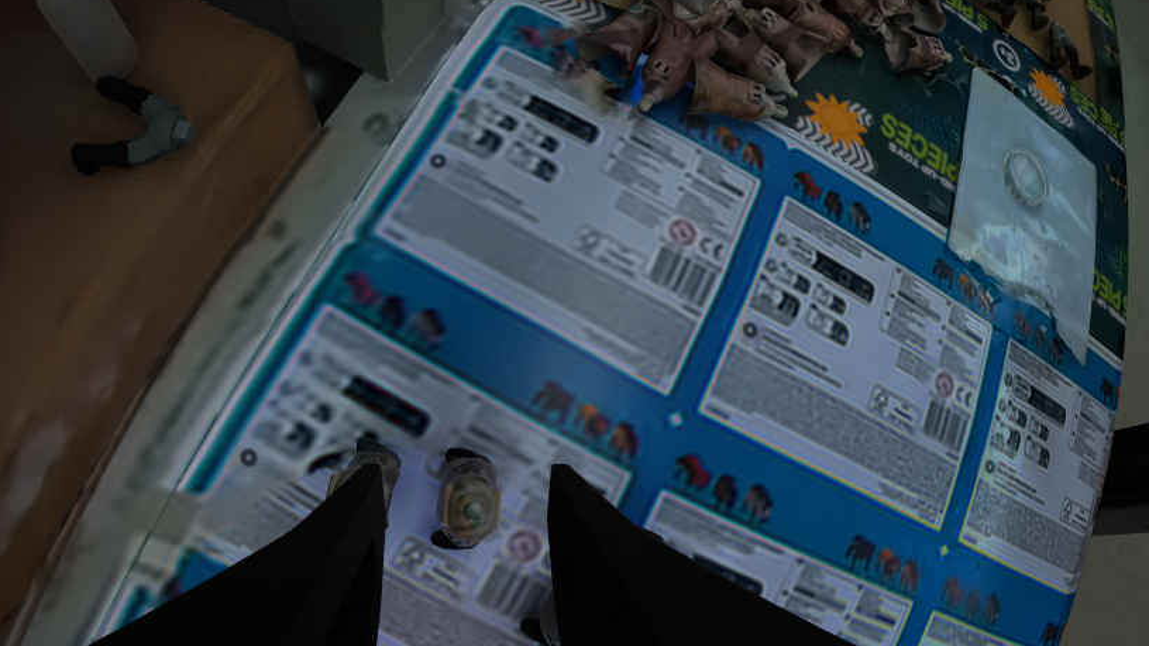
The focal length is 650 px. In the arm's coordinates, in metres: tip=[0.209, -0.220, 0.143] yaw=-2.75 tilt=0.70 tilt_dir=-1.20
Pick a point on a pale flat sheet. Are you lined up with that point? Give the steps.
Pale flat sheet: pixel (1036, 241)
Going straight down, the gripper lands at: (463, 487)
Offset right in the image: about 0.310 m
Offset up in the image: about 0.097 m
Image right, in the arm's axes = (cos(yaw), sin(yaw)) = (cos(-2.75), sin(-2.75)) = (-0.924, -0.382)
Image up, in the arm's axes = (-sin(yaw), cos(yaw)) = (0.382, -0.924)
Move = offset right * image right + offset up * image up = 0.310 * (-0.924, -0.382) + 0.097 * (0.382, -0.924) = (-0.249, -0.208) m
Goal = tip + move = (0.209, -0.220) + (-0.249, -0.208) = (-0.040, -0.428) m
Length of the move = sqrt((-0.249)^2 + (-0.208)^2) = 0.324 m
Lined up (within 0.02 m)? 0.324 >= 0.02, so no
